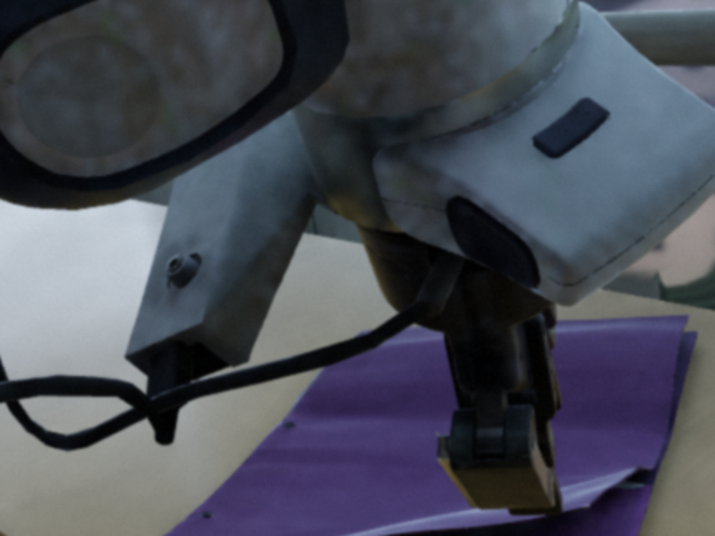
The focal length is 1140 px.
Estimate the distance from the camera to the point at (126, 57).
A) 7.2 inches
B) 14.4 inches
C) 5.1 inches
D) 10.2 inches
D
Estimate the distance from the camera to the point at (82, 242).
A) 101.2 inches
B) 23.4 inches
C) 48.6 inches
C
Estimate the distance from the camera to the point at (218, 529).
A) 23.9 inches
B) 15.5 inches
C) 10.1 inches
A
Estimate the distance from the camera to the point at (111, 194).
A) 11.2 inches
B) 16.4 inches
A
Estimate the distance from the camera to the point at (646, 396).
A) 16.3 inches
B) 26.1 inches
B
